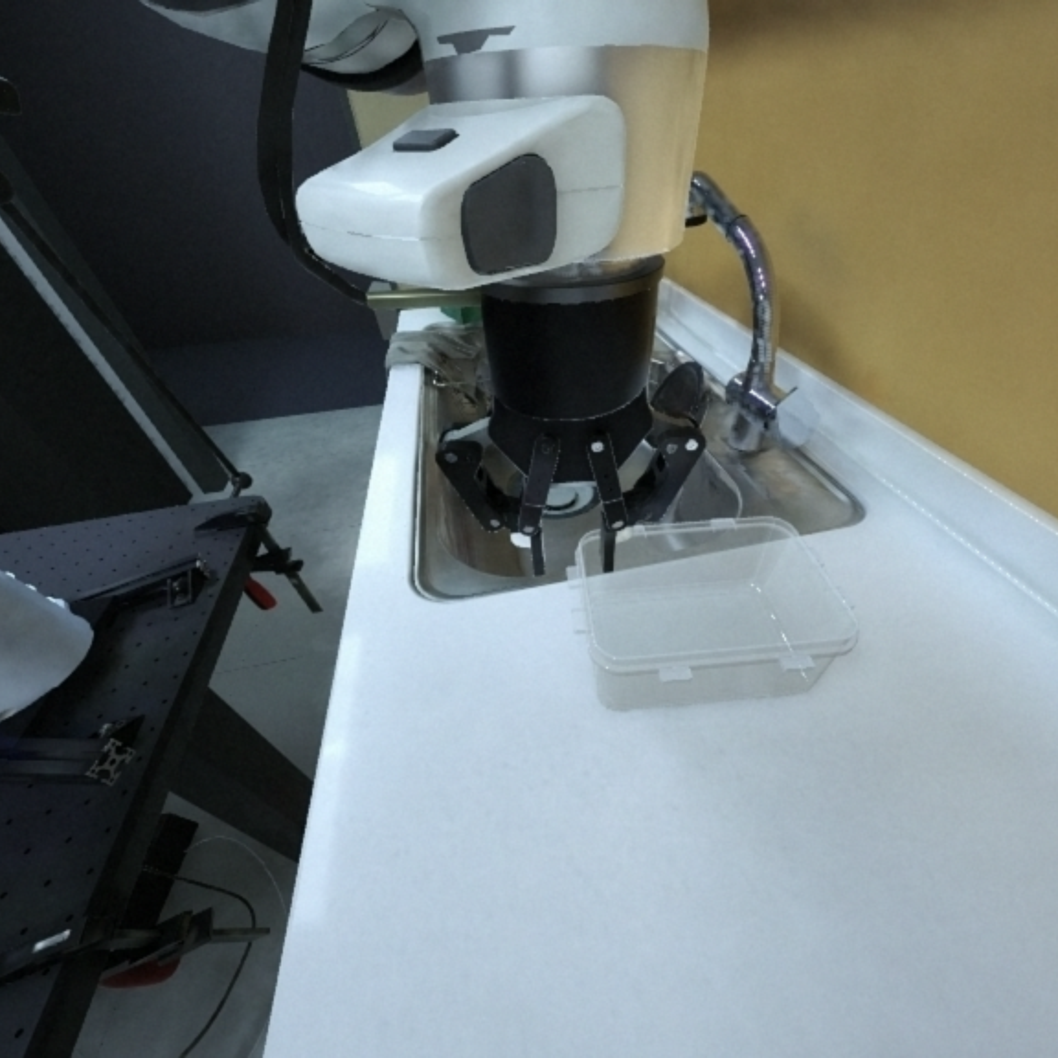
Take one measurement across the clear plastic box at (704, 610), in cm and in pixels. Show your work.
Physical span ≈ 18.6 cm
Edges: (573, 623), (850, 597)
Apparent span = √((850 − 573)² + (623 − 597)²) = 278 px
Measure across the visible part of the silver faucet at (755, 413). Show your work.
Physical span ≈ 11.6 cm
Edges: (755, 362), (755, 451)
Apparent span = 451 − 362 = 89 px
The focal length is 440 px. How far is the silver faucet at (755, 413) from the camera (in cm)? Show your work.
Distance from the camera = focal length × physical span / apparent span = 440 × 11.6 / 89 = 57.3 cm
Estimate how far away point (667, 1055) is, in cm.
20.5
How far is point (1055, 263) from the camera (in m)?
0.35
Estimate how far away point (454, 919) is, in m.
0.24
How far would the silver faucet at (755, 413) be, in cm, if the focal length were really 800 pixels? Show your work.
Distance from the camera = focal length × physical span / apparent span = 800 × 11.6 / 89 = 104.3 cm
